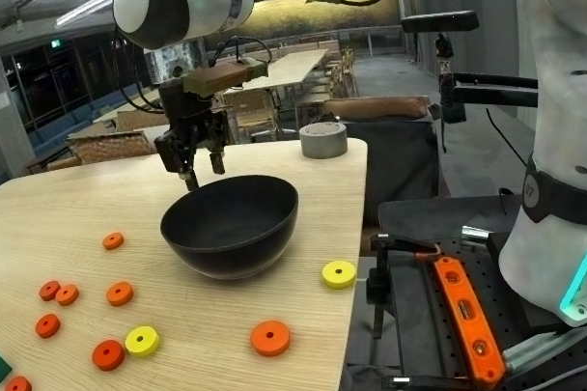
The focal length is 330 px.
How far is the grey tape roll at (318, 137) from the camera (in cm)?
65.3
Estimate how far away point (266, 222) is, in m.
0.462
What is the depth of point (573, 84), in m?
0.177
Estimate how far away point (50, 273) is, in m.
0.475
